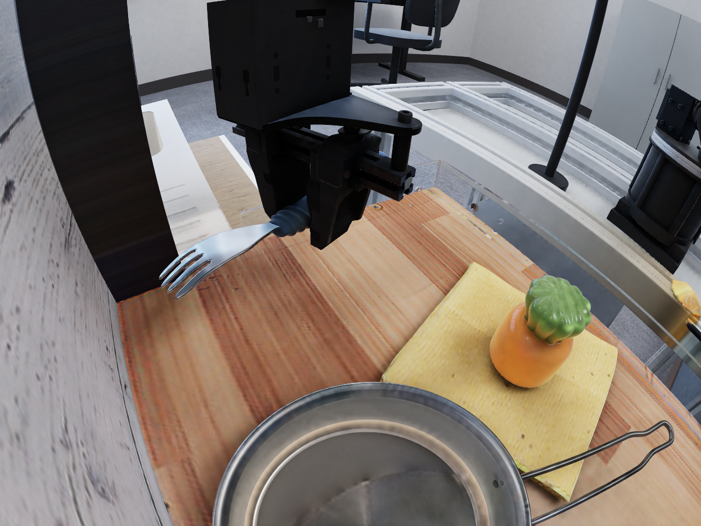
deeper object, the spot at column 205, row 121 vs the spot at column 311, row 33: The spot at column 205, row 121.
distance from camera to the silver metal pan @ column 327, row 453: 12.8 cm.
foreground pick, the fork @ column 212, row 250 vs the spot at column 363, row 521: The spot at column 363, row 521.
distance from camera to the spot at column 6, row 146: 6.6 cm.
